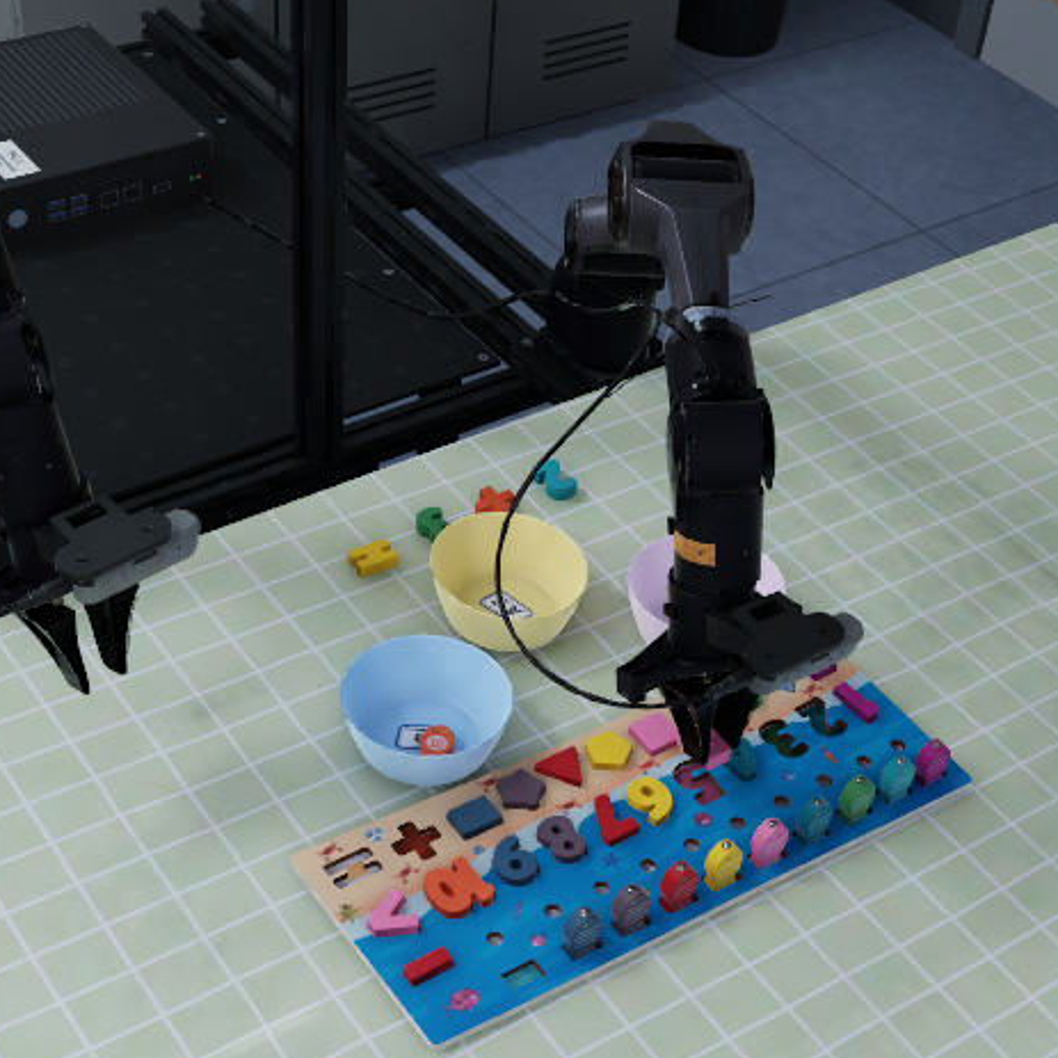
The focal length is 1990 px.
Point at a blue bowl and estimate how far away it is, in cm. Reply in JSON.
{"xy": [476, 684], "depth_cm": 141.7}
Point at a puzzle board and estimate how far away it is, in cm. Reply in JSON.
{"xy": [821, 746], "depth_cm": 143.1}
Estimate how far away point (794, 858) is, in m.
1.350
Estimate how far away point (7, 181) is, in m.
1.816
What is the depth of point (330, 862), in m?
1.301
